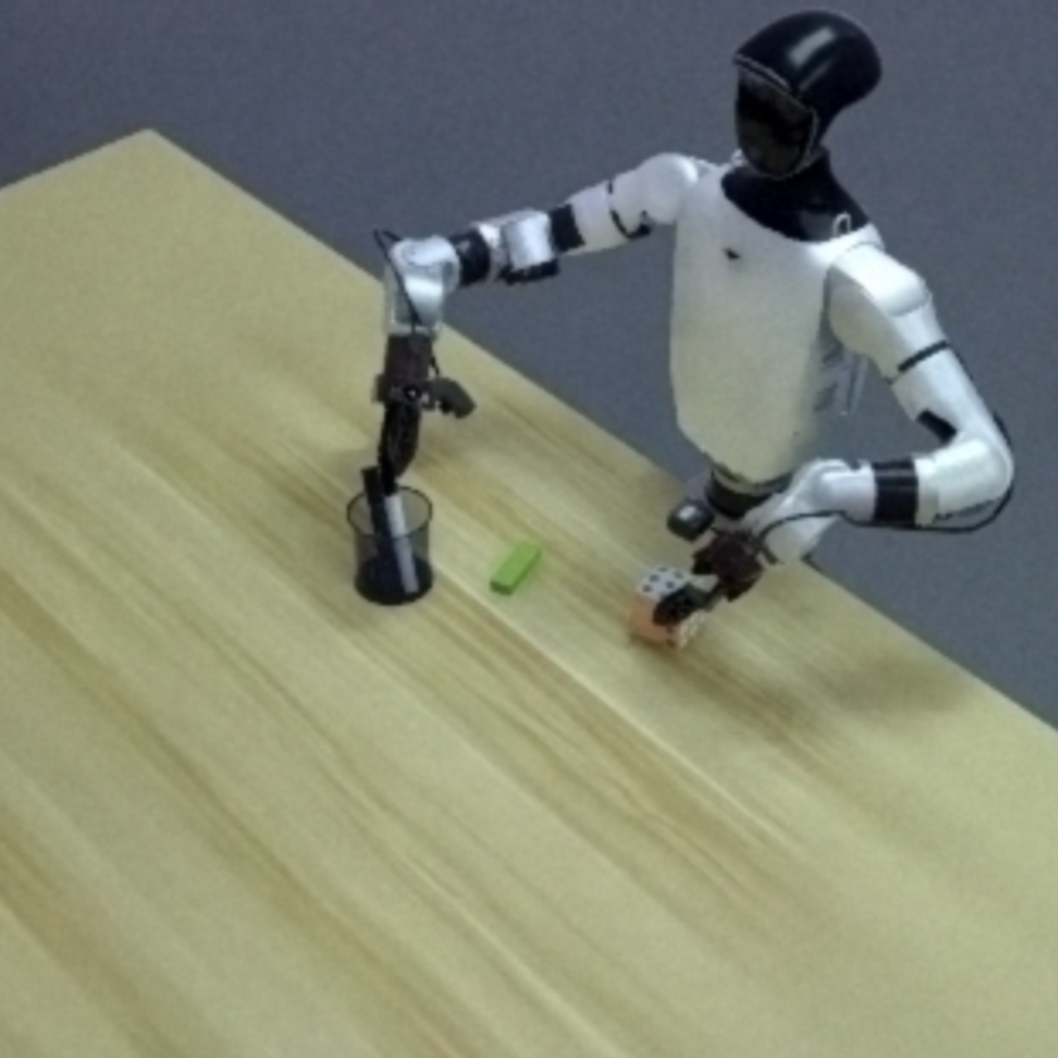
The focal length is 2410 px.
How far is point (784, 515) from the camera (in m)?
2.239
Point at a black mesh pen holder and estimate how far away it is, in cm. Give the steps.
Location: (399, 559)
Opposite edges: (354, 548), (428, 544)
Size in pixels = sqrt((428 - 354)^2 + (548 - 544)^2) = 74 px
Actual size: about 7.5 cm
Depth = focal length * actual size / size in pixels = 2410 * 7.5 / 74 = 244.3 cm
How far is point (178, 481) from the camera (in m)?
2.631
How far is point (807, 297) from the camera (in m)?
2.325
